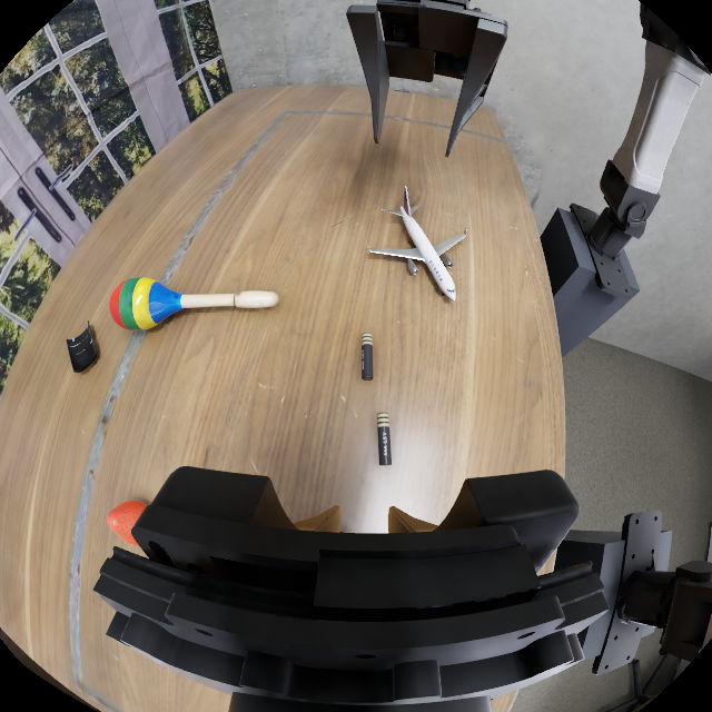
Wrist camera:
Tell me the end-effector-frame translation to the battery cover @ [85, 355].
[A] left by 33.7 cm / up by 2.4 cm / forward by 14.3 cm [B] right by 33.7 cm / up by 2.4 cm / forward by 14.3 cm [C] right by 33.7 cm / down by 2.4 cm / forward by 14.3 cm [D] left by 33.7 cm / down by 2.4 cm / forward by 14.3 cm
A
Tell me the along-axis distance from the gripper's tips to the battery @ [366, 374].
[A] 24.0 cm [B] 13.7 cm
B
Distance between end-effector fingertips and the colorful maraca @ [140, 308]?
[A] 27.4 cm [B] 13.5 cm [C] 19.2 cm
A
How much higher or lower than the tool line is the white toy airplane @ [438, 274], as seen by the wrist camera?
[A] down by 9.0 cm [B] up by 9.0 cm
B
What lateral offset separates the white toy airplane from the gripper's fingertips?
[A] left by 7.4 cm [B] right by 7.4 cm
B
The gripper should point straight at the battery @ [366, 374]. How far must it move in each in-plane direction?
Right by 0.1 cm / up by 1.2 cm.
Is the fingertip distance to the spot at [397, 373] shorter than 30 cm?
[A] No [B] Yes
B
Move the jaws to point at the spot at [342, 187]: how far each way?
[A] right by 3.5 cm / down by 19.6 cm [B] left by 3.5 cm / up by 19.6 cm [C] left by 3.5 cm / down by 19.6 cm [D] right by 3.5 cm / up by 19.6 cm
B
